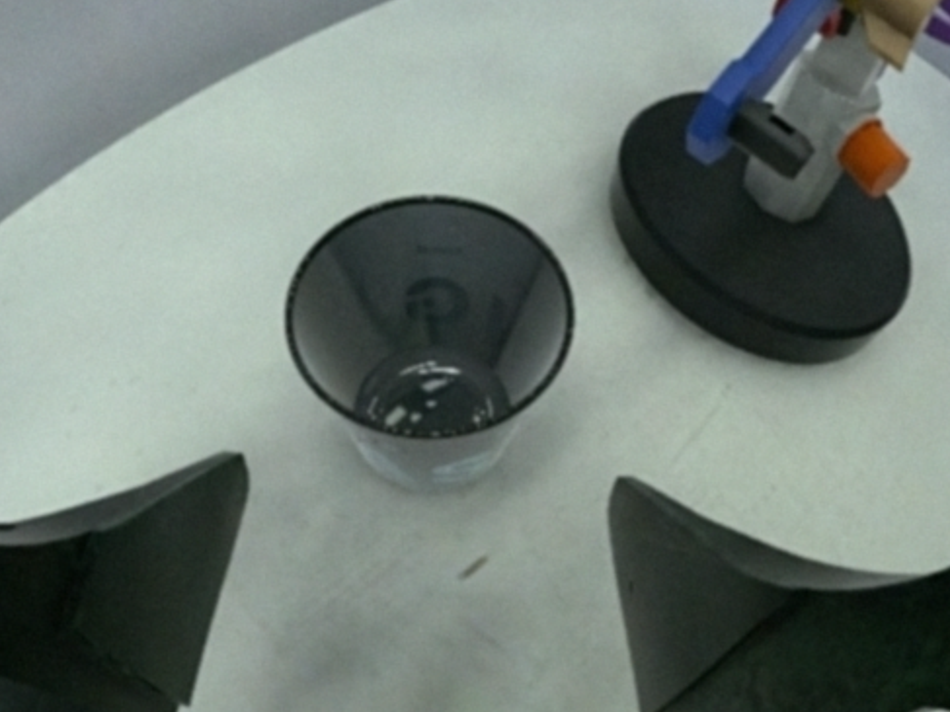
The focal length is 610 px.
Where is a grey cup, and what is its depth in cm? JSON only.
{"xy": [420, 416], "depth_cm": 26.3}
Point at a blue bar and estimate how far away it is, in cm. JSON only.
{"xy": [757, 131], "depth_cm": 13.1}
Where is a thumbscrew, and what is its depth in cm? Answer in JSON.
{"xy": [867, 157], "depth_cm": 22.2}
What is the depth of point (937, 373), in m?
0.282
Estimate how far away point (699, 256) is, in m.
0.273
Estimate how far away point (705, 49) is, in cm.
43.1
